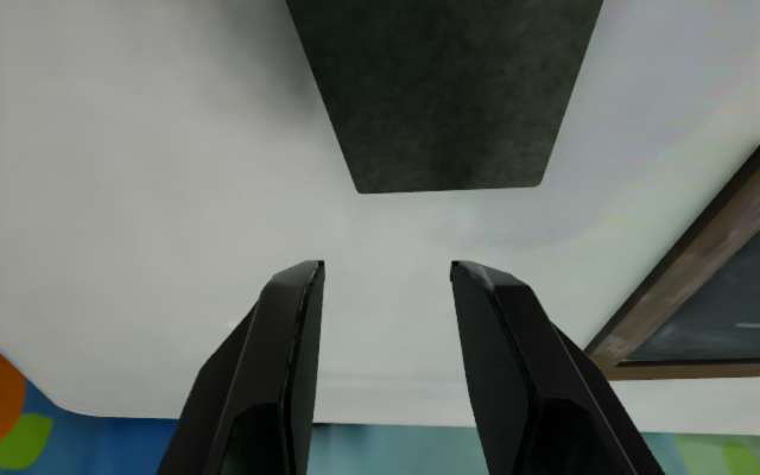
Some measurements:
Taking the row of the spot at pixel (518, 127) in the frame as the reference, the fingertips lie below it.
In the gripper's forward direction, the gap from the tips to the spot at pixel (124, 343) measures 9.5cm.
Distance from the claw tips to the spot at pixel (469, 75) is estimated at 5.0cm.
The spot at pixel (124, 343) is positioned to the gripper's left.
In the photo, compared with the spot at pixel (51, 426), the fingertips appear higher.
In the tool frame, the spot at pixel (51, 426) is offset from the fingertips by 23.7cm left, 21.0cm down and 12.0cm forward.
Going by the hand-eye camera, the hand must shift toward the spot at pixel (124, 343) down.
